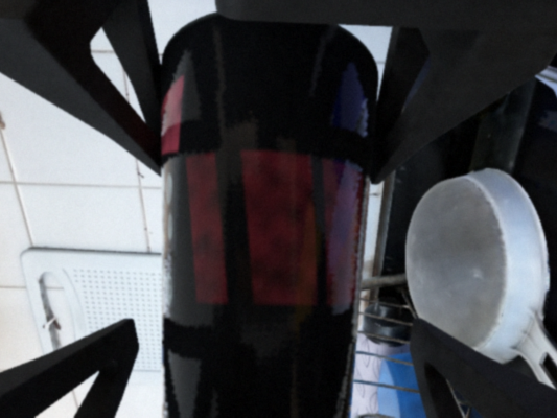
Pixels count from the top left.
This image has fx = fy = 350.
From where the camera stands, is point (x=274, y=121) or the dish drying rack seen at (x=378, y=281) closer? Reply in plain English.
The closer one is point (x=274, y=121).

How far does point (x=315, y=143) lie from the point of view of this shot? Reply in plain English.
It's 10.2 centimeters away.

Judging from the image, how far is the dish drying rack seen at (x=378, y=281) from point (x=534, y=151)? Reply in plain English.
23.1 centimeters

